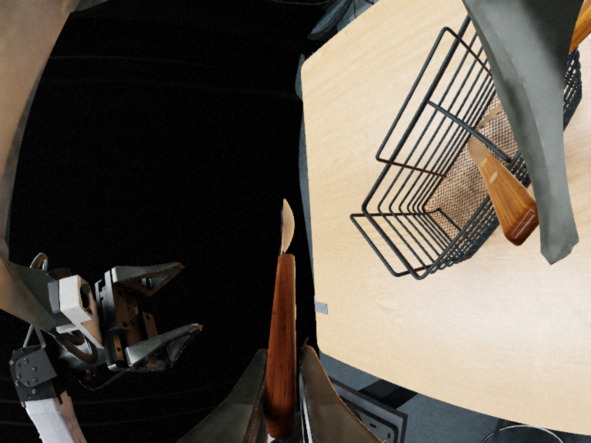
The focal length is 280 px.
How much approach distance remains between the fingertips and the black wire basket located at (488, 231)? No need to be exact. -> approximately 0.12 metres
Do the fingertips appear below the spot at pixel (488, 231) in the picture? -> yes
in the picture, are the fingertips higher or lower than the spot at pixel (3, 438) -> higher
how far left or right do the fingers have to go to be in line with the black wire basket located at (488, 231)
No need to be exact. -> 0.17 metres right
